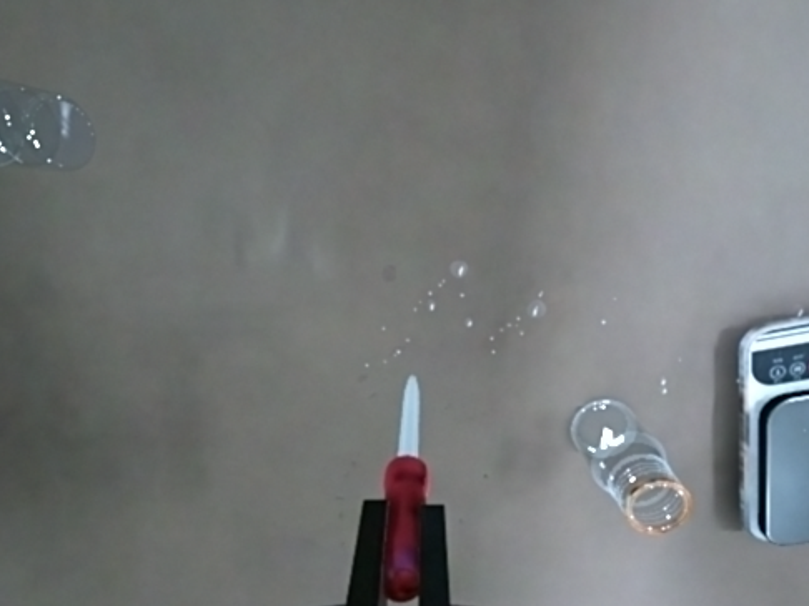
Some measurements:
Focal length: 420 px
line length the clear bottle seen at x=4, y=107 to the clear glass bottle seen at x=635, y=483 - 45.8 cm.
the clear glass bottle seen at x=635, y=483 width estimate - 5.3 cm.
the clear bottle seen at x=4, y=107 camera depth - 25.0 cm.
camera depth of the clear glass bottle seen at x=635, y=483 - 27.4 cm.
